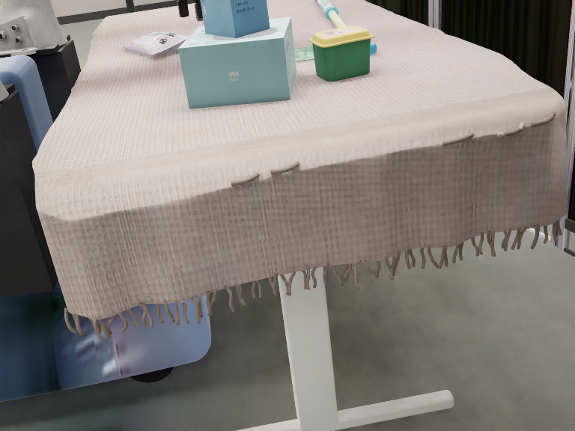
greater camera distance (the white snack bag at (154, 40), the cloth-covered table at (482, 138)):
the white snack bag
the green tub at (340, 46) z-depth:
1035 mm
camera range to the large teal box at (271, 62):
971 mm
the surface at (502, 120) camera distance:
843 mm
